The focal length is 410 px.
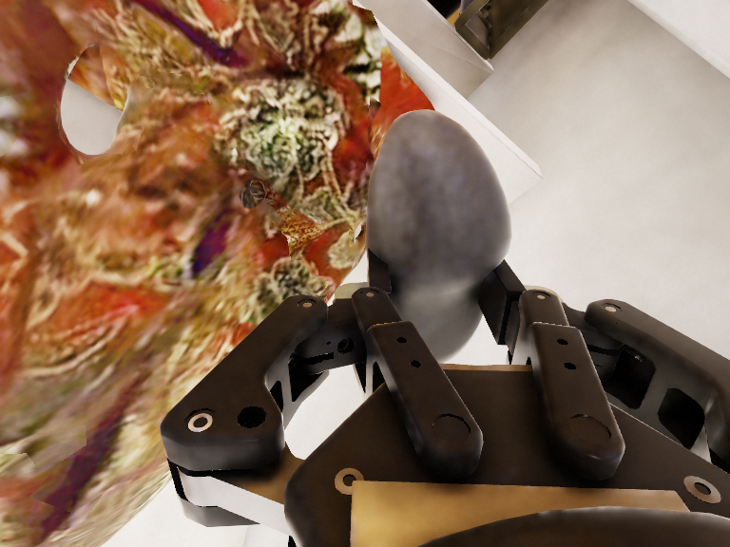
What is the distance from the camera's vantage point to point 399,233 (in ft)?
0.449

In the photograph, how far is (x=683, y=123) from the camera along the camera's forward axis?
228 millimetres

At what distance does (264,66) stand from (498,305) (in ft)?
0.613

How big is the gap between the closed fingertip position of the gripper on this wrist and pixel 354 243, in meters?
0.129

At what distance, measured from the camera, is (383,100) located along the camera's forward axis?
0.250 m

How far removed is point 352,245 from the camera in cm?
29.1

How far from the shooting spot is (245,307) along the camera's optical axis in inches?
9.49

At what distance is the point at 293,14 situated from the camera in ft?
0.730

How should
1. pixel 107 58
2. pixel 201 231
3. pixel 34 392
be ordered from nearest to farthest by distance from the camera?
pixel 34 392
pixel 201 231
pixel 107 58

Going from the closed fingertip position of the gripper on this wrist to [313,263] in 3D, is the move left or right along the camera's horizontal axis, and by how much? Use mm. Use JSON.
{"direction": "left", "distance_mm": 64}

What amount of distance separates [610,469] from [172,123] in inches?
9.78

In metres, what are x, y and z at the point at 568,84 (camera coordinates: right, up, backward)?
(0.163, 0.152, -0.330)

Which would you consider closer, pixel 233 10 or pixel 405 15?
pixel 233 10

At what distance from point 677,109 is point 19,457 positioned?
355 mm

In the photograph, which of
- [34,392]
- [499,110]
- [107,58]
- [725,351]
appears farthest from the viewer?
[499,110]

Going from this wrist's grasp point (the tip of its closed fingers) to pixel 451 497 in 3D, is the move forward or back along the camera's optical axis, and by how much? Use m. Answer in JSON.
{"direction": "back", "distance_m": 0.104}

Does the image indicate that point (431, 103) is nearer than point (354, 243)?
Yes

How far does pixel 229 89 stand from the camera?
0.774 feet

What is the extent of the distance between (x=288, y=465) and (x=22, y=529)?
0.159 meters

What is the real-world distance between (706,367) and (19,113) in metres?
0.269

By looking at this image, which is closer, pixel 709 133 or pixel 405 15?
pixel 709 133

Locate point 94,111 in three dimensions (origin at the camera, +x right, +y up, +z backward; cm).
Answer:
(-19.5, 11.7, -28.9)

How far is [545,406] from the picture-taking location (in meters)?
0.082

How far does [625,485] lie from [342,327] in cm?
7.4

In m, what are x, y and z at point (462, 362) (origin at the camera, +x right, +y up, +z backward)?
(0.066, -0.060, -0.278)

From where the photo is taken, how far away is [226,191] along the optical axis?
23.5 centimetres

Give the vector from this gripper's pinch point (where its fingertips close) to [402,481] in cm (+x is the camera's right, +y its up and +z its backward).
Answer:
(-2.1, -3.8, 10.1)
